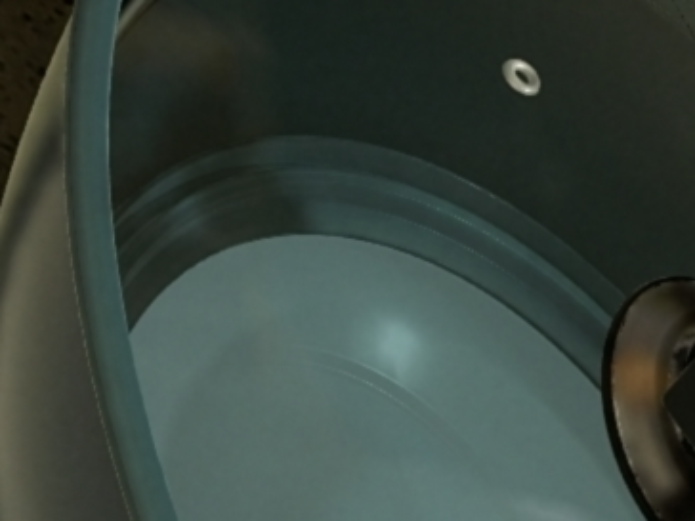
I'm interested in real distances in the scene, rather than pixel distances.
How far apart, point to point, are the spot at pixel (79, 105) and the spot at pixel (20, 0)?

Around 19.9 centimetres

distance from camera to the spot at pixel (41, 69)?

Around 38.6 centimetres

Give an estimate of the distance between the spot at pixel (659, 416) and the spot at pixel (41, 69).

Around 17.9 centimetres

Under 9 centimetres from the camera, the spot at pixel (79, 105)? Yes or no?

No

Which of the spot at pixel (659, 416) or the spot at pixel (20, 0) is the shorter distance from the camera?

The spot at pixel (659, 416)

